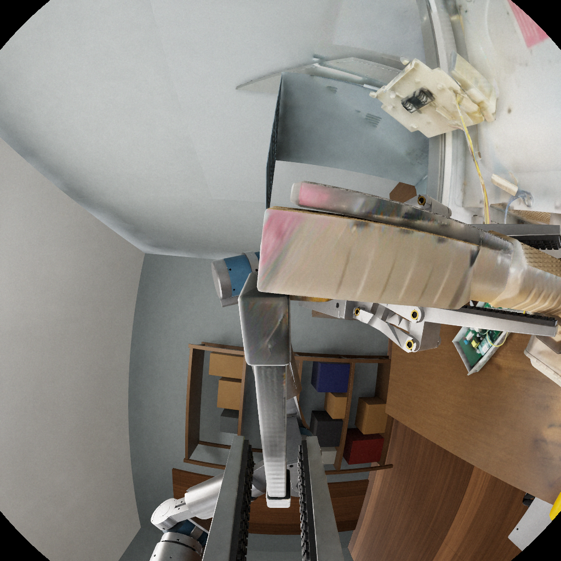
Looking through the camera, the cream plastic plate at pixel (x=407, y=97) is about 0.17 metres away.
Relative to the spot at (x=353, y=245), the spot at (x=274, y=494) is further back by 0.05 metres.
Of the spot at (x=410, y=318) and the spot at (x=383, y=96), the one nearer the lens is the spot at (x=410, y=318).
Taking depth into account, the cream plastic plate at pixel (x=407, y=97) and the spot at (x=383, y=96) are 0.03 metres apart.
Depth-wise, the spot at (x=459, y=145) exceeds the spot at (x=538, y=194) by 0.09 metres.
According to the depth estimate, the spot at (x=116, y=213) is 1.39 metres from the camera.
